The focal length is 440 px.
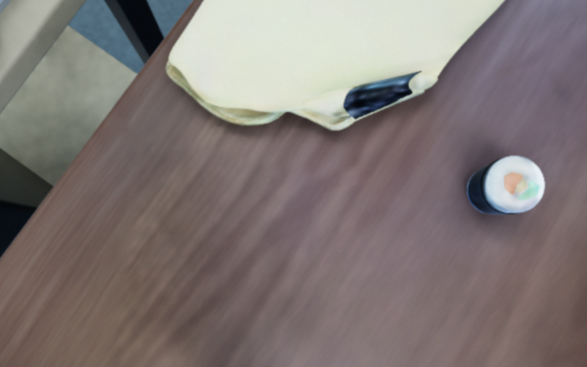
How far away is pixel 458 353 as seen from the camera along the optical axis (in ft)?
0.857

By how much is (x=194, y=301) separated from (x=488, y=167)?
0.185 metres

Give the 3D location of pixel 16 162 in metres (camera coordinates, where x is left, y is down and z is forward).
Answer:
(0.496, -0.038, 0.758)

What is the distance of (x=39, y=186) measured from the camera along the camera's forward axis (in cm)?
69.5

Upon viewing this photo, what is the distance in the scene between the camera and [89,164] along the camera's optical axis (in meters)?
0.262

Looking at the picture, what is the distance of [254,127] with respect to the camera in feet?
0.896

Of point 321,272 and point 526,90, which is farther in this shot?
point 526,90

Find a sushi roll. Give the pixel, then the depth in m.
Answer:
(490, 186), 0.248 m

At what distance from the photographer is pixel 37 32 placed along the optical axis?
0.979 feet

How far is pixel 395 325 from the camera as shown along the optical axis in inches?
10.28

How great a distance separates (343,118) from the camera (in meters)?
0.270

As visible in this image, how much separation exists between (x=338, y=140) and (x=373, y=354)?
13.0cm

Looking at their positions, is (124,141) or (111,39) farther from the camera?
(111,39)

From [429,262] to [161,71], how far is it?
201mm

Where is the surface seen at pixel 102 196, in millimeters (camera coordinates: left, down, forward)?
(116, 8, 260)

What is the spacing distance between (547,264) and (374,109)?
0.140m

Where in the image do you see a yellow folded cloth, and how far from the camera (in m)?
(327, 11), 0.268 m

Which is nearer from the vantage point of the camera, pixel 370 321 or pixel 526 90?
pixel 370 321

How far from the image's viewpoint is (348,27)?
0.885 ft
